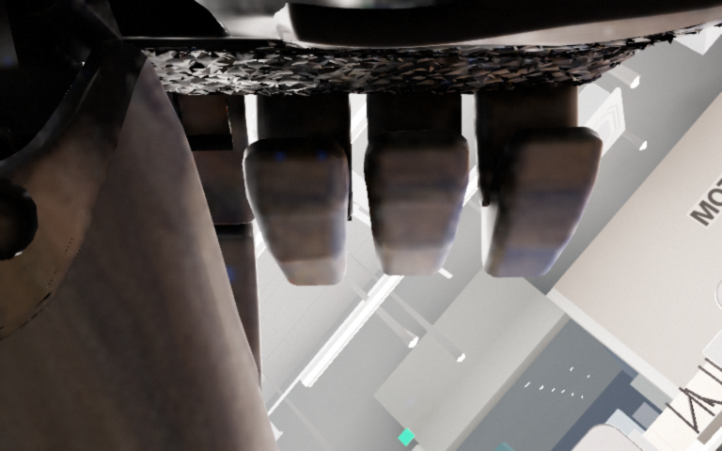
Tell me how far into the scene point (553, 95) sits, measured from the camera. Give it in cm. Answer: Point (553, 95) sits about 11.8 centimetres away.
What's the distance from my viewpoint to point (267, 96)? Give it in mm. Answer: Looks like 125 millimetres.
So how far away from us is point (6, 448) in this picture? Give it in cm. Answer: 4.2 centimetres, roughly.
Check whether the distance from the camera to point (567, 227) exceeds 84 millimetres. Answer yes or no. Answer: yes
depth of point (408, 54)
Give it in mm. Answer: Approximately 84 millimetres.
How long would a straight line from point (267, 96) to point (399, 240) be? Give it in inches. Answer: It's about 1.5 inches.
